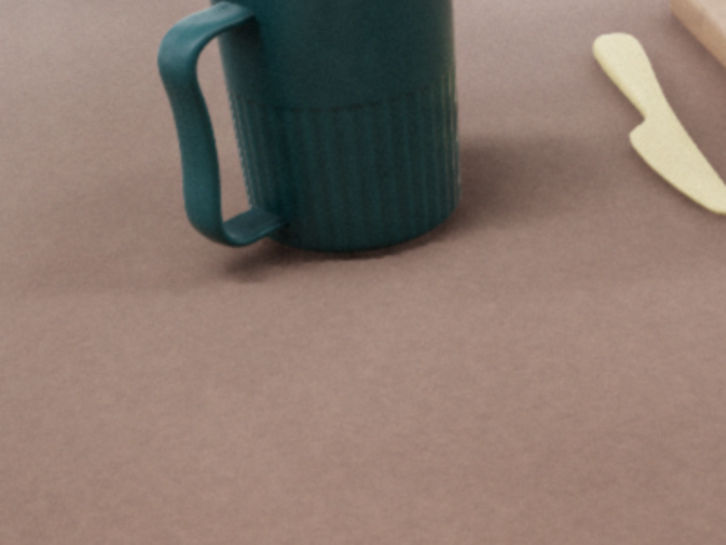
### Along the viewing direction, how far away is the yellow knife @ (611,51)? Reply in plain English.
That's 53.8 cm.

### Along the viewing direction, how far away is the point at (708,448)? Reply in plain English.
That's 31.0 cm.

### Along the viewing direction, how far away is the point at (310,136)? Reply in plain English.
That's 39.3 cm.

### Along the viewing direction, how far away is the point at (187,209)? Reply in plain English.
That's 40.1 cm.

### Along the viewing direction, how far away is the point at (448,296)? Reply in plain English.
That's 38.9 cm.

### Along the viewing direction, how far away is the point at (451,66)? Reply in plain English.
That's 40.7 cm.

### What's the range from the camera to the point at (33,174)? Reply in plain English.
Close to 50.4 cm.

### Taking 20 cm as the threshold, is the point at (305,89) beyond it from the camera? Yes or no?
yes

